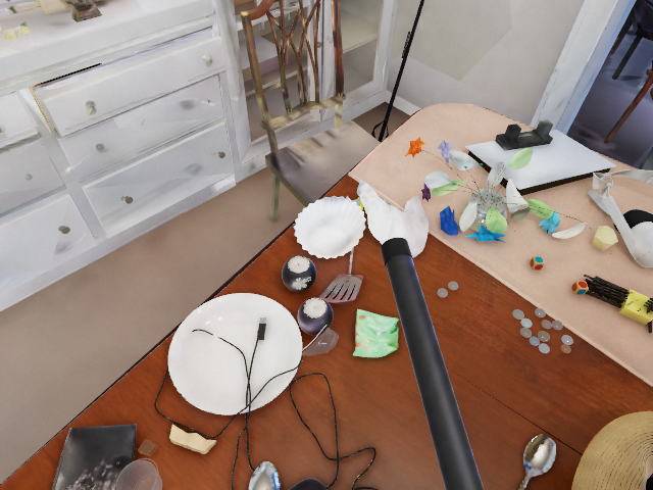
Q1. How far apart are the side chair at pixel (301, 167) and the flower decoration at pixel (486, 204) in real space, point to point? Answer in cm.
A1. 81.3 centimetres

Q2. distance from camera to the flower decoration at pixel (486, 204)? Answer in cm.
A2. 95.7 centimetres

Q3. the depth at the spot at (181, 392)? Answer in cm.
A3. 69.6 centimetres

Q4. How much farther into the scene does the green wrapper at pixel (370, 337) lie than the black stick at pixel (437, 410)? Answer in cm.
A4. 46.5 centimetres

